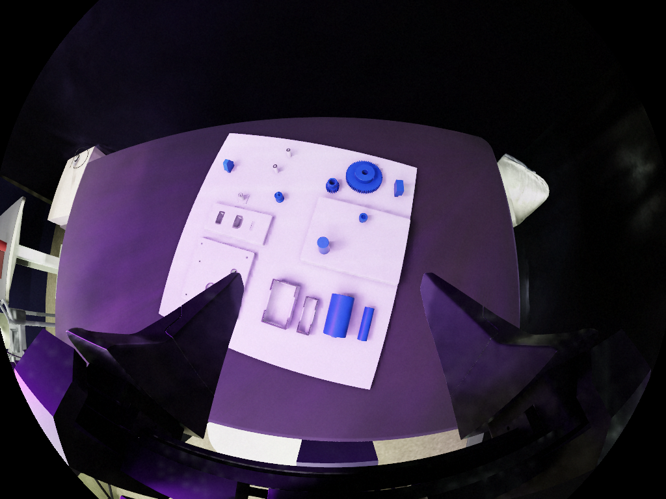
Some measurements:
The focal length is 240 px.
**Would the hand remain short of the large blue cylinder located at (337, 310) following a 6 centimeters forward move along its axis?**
yes

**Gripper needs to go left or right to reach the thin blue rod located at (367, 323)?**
right

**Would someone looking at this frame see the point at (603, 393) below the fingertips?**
yes

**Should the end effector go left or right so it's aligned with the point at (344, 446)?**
right

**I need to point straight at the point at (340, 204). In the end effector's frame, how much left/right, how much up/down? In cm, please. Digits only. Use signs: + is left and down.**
-1.2, 5.0

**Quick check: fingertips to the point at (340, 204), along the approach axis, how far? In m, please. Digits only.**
0.265

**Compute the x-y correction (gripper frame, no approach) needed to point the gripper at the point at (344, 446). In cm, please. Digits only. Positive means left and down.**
-2.2, 42.3

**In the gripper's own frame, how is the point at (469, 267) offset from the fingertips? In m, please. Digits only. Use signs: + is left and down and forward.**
-0.236, 0.136, 0.211

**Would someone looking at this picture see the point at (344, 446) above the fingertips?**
no

